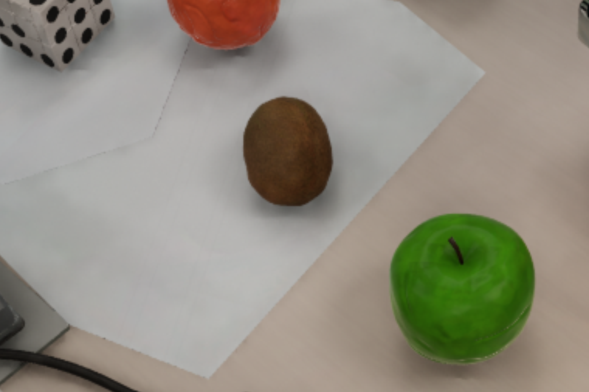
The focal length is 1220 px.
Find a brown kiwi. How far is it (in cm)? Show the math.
Position in the image: (290, 177)
Endpoints: (288, 97), (288, 205)
Size in the image = 205 - 97 = 108 px
Actual size ≈ 6.7 cm
Depth = focal length · actual size / size in the image = 1220 · 6.7 / 108 = 75.7 cm
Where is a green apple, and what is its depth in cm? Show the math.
Position in the image: (433, 281)
Endpoints: (461, 214), (461, 363)
Size in the image = 363 - 214 = 149 px
Actual size ≈ 8.1 cm
Depth = focal length · actual size / size in the image = 1220 · 8.1 / 149 = 66.3 cm
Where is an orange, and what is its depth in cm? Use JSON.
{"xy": [223, 6], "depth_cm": 79.1}
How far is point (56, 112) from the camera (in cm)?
82.2
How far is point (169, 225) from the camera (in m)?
0.762
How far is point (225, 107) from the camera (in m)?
0.817
